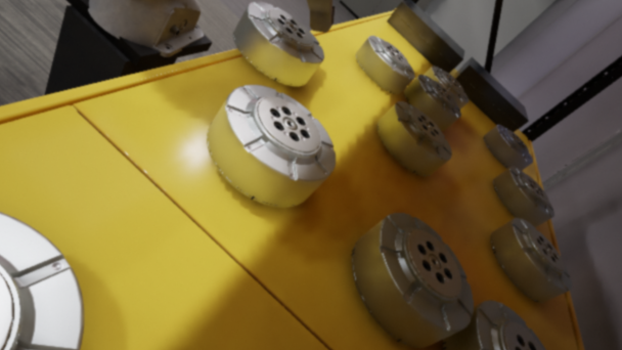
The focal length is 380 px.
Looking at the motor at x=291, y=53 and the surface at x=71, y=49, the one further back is the surface at x=71, y=49.
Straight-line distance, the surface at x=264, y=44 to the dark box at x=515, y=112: 684 mm.
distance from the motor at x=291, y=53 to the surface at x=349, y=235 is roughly 183 mm
